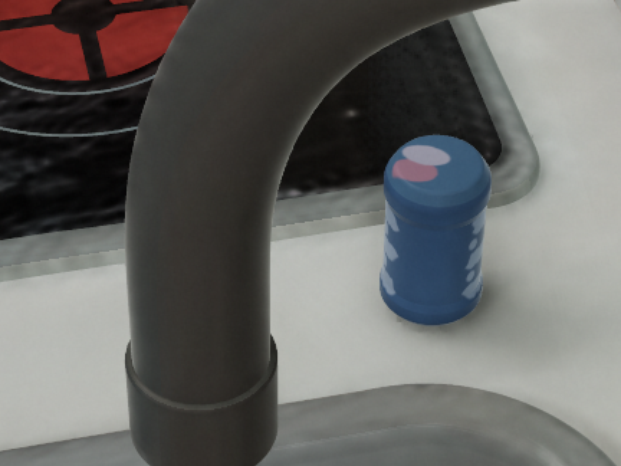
What distance separates the blue container at x=434, y=235 from the camera? 442mm
Let's figure out how wide the blue container at x=434, y=235 is. 20mm
How far does the tap spout at x=190, y=145 lie from the point of view of this shot? 290mm
Measure longest side of the blue container at x=434, y=235. 40mm
